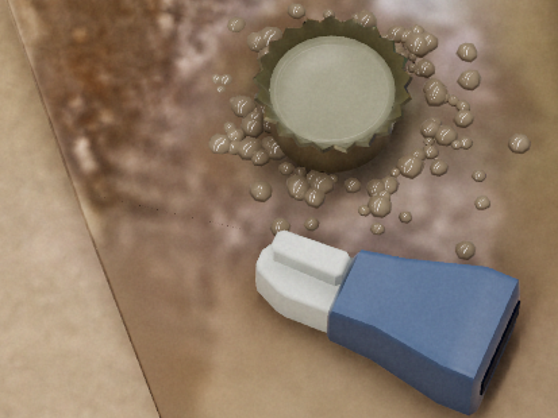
<question>How far do you reckon the round serrated-edge container @ (315, 104) is from the surface at (81, 228) (mm)?</question>
<answer>Around 52 mm.</answer>
<question>Guess how far the round serrated-edge container @ (315, 104) is from the lens. In mm, please.</question>
<answer>Around 744 mm.</answer>
<question>Find the distance between the surface at (423, 8) and the camera. In mm, please.</question>
<answer>Around 768 mm.</answer>
<question>distance camera the surface at (249, 205)
In mm, please.</question>
<answer>Around 746 mm.</answer>
<question>What distance separates the surface at (81, 228) from the camera (mm)?</question>
<answer>Around 746 mm.</answer>
<question>Compute the depth of the surface at (387, 92) in camera coordinates. In mm, please.</question>
<answer>Around 745 mm.</answer>
<question>Measure how far the surface at (84, 213) and the surface at (387, 92) are from each other. In mm, please.</question>
<answer>Around 64 mm.</answer>
